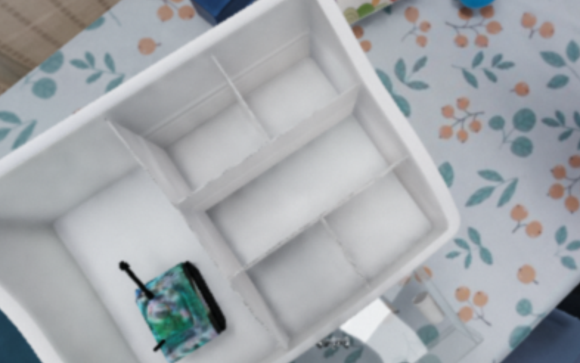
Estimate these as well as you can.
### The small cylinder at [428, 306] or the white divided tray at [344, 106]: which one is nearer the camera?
Between the small cylinder at [428, 306] and the white divided tray at [344, 106], the lens is nearest to the white divided tray.

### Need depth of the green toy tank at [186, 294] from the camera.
The green toy tank at [186, 294] appears at a camera distance of 0.160 metres.

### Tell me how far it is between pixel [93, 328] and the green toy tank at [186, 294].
The real-world distance between pixel [93, 328] and the green toy tank at [186, 294] is approximately 0.055 metres.

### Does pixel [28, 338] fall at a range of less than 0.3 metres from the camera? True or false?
True

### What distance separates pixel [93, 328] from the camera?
Pixel [93, 328] has a depth from the camera of 0.164 metres.

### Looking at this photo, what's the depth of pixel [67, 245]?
Seen from the camera, pixel [67, 245] lies at a depth of 0.192 metres.

